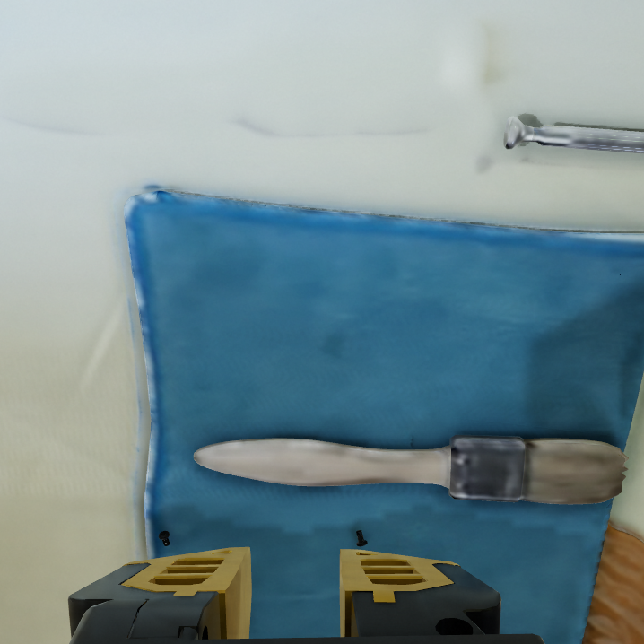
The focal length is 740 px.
the silver screwdriver seen at column 512, row 126 camera distance (centimetres): 24.5
point-to-point distance the spot at column 248, row 535–the silver screwdriver seen at column 512, row 126 (centimetres): 18.8
estimated 3D distance, the wooden paintbrush seen at column 547, row 458 to the spot at column 430, row 255 (centimetres): 8.7
measured distance the spot at column 592, row 491 to the spot at column 510, row 514 (centimetres): 3.3
the wooden paintbrush seen at column 547, row 458 depth value (centimetres): 27.3
depth reading for the spot at column 510, row 514 (centimetres): 29.0
the spot at column 430, row 255 camera range (centimetres): 26.5
